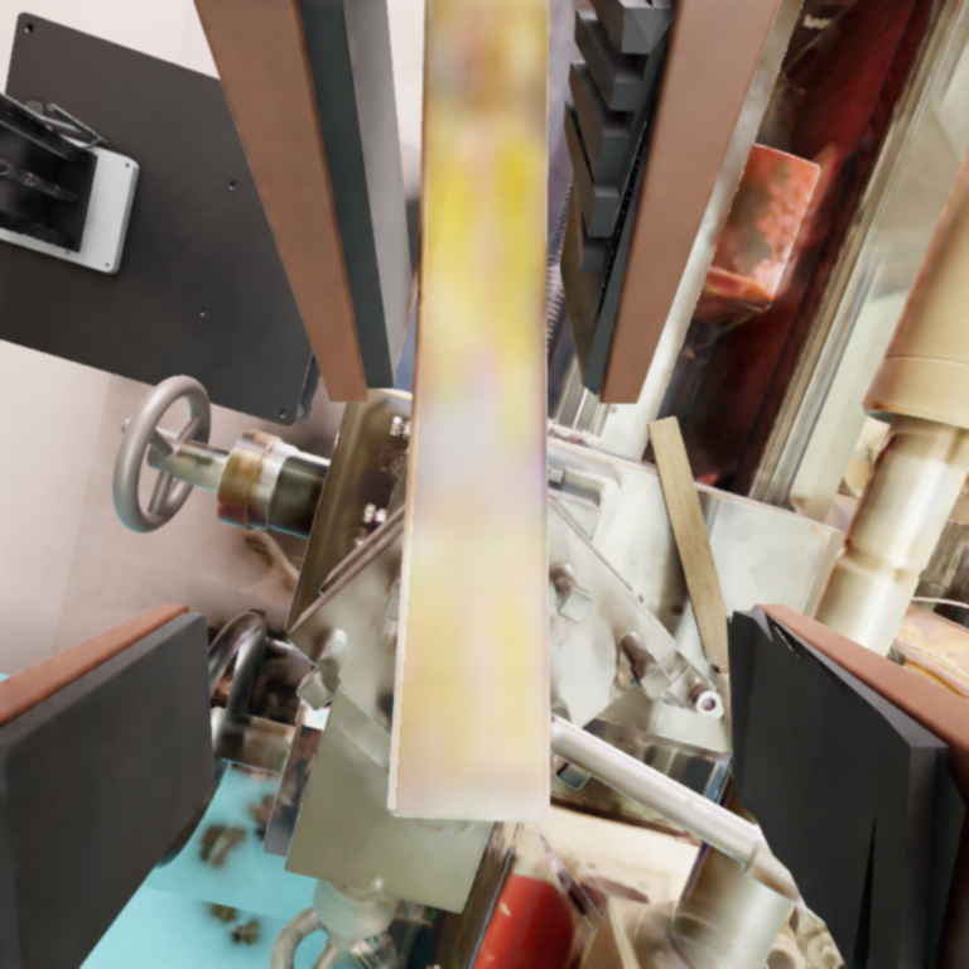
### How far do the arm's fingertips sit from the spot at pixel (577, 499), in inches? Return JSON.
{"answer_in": 11.1}

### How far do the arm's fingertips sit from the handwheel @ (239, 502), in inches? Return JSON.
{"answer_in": 17.0}

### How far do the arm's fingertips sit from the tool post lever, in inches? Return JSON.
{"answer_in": 5.6}

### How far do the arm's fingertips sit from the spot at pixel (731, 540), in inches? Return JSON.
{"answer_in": 16.6}

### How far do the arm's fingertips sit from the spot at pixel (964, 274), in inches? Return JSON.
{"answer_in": 12.1}

